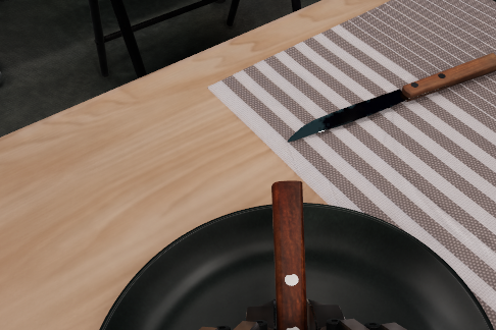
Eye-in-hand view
Relative to my gripper, is the knife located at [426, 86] on the left or the right? Answer in JSON.
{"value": "right"}

Check the wrist cam and decide if the hand goes up or down to aim at the knife. Answer in JSON.
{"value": "up"}

Looking down the gripper's axis, how far ahead of the tips is the knife (mm)? Answer in JSON.
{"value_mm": 176}

